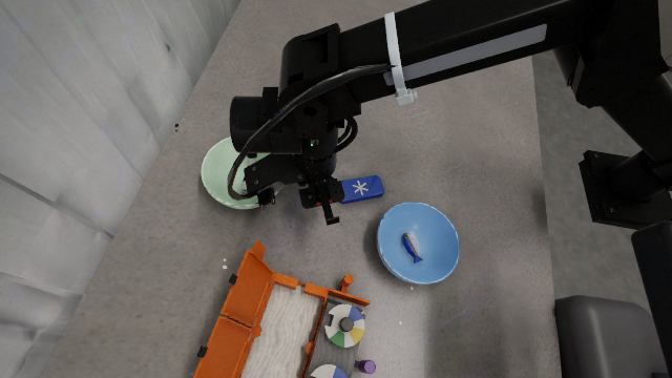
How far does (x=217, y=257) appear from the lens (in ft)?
1.69

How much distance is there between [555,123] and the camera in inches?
70.09

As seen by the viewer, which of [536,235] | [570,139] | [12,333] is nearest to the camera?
[12,333]

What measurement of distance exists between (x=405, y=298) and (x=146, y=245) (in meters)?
0.40

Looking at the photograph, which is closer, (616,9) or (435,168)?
(616,9)

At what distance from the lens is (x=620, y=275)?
1.44 meters

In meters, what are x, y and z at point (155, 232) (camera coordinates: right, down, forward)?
(-0.274, 0.066, 0.519)

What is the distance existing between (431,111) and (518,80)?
25.3 centimetres

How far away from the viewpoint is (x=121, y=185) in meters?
0.53

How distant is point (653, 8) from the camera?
0.713ft

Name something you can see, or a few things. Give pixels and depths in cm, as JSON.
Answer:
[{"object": "orange box", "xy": [256, 290], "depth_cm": 42.6}, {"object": "sardine", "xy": [413, 250], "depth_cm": 54.5}, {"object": "blue block", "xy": [361, 193], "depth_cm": 58.3}, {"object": "blue bowl", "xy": [429, 233], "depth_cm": 56.7}]

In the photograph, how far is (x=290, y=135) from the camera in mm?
360

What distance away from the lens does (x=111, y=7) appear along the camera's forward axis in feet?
1.38

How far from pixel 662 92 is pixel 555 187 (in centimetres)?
148.4

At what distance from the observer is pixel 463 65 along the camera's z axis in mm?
278

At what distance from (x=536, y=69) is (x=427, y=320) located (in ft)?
6.41

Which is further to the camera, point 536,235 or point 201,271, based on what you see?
point 536,235

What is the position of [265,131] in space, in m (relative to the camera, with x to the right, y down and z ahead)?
(-0.054, -0.043, 0.259)
